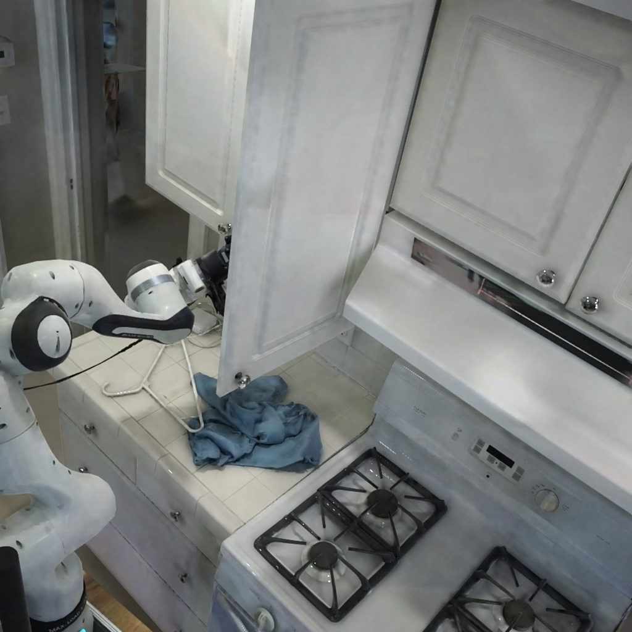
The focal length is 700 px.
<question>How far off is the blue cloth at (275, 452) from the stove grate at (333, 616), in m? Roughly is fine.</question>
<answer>Straight line: 0.4 meters.</answer>
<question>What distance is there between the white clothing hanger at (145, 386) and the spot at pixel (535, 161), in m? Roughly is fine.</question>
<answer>~1.2 meters</answer>
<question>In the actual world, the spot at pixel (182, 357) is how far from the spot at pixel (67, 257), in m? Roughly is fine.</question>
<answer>1.3 meters or so.</answer>
